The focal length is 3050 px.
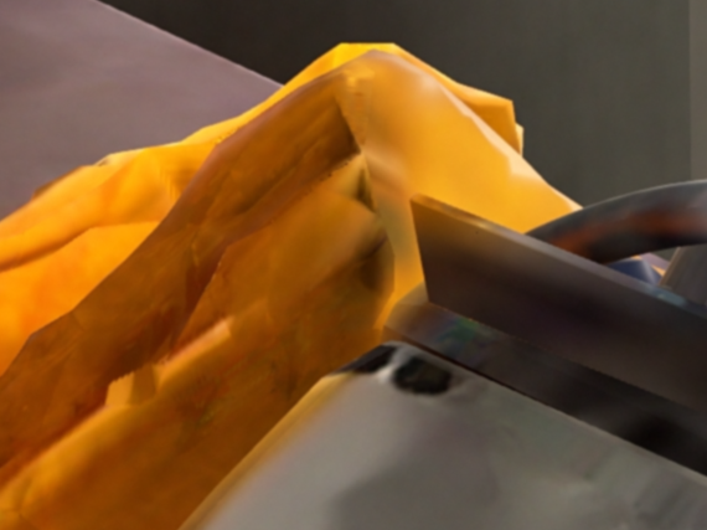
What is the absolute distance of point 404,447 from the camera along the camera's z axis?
13.14 inches

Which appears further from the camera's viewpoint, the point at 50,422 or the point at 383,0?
the point at 383,0

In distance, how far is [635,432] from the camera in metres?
0.34

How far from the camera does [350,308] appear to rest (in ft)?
1.50

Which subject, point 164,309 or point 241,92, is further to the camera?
point 241,92

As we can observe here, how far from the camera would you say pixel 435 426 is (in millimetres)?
335

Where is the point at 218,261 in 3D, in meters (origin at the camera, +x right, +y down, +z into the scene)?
(-0.021, -0.001, 0.487)

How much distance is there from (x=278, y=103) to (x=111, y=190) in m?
0.10

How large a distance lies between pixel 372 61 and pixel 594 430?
164 mm

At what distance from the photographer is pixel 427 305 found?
356 millimetres

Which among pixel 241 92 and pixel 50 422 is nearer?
pixel 50 422

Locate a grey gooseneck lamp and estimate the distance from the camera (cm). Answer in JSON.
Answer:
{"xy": [676, 206], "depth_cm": 32.5}

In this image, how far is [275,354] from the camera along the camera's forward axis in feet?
1.54

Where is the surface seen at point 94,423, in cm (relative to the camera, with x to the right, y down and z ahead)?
(-4.3, 2.6, 50.5)

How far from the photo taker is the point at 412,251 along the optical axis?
458 mm

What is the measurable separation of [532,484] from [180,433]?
0.17 m

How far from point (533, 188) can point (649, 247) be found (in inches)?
6.97

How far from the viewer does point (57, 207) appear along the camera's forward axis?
0.63 meters
